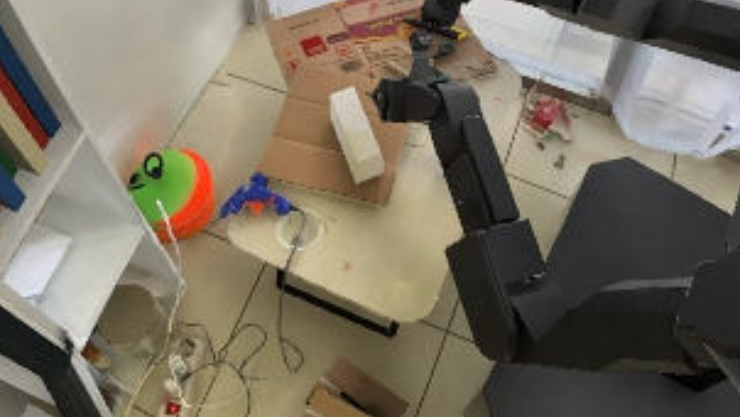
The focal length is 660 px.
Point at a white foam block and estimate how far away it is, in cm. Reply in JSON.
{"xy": [349, 109], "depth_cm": 112.3}
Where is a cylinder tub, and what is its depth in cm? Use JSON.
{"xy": [123, 310], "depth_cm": 120.5}
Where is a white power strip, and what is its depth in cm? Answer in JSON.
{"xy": [192, 349], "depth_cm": 125.1}
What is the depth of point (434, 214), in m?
1.140
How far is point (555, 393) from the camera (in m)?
1.011
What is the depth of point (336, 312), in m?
1.306
